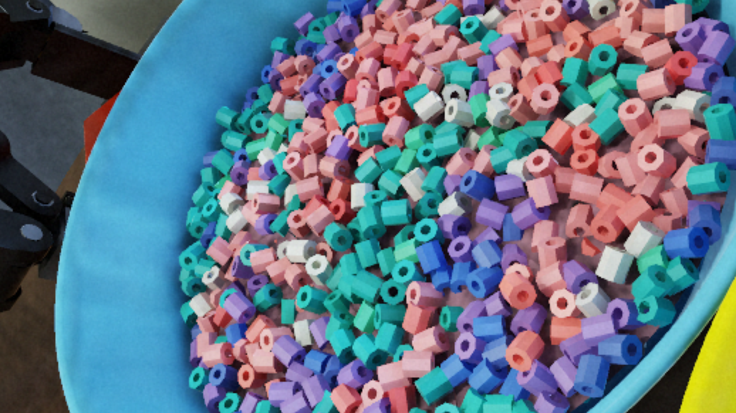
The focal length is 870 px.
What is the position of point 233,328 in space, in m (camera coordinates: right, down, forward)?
(-0.031, 0.028, 0.203)

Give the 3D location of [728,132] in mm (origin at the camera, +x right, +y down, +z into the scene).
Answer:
(64, -13, 155)

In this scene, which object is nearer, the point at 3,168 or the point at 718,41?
the point at 718,41

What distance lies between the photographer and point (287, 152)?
21.9 centimetres

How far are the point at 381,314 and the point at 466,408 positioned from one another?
2.8 cm

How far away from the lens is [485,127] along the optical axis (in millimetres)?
190

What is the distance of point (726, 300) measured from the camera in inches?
4.60

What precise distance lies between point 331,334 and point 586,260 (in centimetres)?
5.6

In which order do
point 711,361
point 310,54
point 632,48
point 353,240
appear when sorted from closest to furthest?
point 711,361 → point 632,48 → point 353,240 → point 310,54

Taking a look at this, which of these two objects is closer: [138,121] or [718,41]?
[718,41]

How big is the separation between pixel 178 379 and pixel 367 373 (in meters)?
0.05

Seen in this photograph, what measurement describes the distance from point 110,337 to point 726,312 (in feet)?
0.47

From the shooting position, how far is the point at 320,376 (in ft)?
0.59

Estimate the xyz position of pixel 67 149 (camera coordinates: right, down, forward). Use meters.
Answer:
(-0.469, -0.089, 1.376)

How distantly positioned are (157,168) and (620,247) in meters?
0.13

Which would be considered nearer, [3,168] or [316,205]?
[316,205]

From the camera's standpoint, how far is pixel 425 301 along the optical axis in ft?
0.57

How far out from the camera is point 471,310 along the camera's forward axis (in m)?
0.17

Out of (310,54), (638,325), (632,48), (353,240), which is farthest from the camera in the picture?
(310,54)

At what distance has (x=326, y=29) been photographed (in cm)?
23.9

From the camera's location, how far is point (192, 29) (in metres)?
0.25

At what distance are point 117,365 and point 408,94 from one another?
0.299 ft

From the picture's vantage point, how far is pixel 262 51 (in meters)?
0.25
